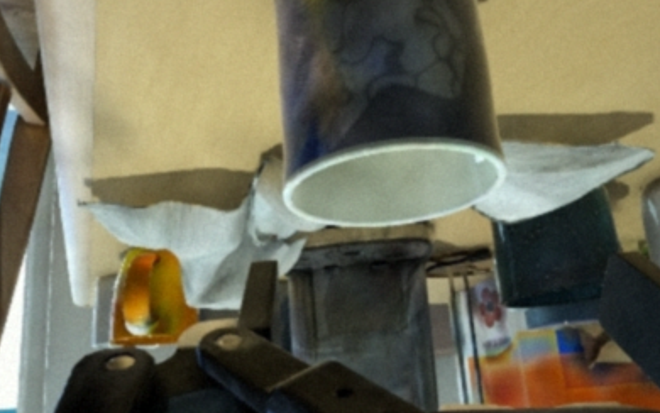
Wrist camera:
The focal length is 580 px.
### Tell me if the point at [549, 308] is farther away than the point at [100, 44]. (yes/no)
yes

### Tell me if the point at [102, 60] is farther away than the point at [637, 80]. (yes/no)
no

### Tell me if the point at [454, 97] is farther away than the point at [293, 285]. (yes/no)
no

